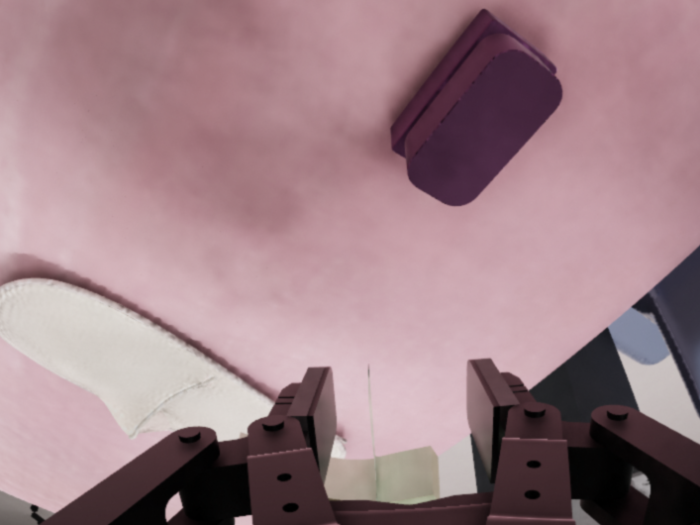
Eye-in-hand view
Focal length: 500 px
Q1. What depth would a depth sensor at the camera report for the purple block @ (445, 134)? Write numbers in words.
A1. One hundred fifty-nine millimetres

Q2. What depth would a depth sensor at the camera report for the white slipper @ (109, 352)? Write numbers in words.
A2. Two hundred seventy-nine millimetres

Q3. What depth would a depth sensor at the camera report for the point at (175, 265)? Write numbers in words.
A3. Two hundred fifty-three millimetres

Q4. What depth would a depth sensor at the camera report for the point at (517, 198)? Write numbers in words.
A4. Two hundred eighteen millimetres

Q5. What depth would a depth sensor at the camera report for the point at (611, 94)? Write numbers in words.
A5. One hundred eighty-two millimetres

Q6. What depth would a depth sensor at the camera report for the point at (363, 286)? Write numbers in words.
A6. Two hundred fifty-seven millimetres

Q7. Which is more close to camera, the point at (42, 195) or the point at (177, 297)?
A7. The point at (42, 195)

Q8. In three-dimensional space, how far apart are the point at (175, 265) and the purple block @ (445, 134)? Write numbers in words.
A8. One hundred sixty millimetres

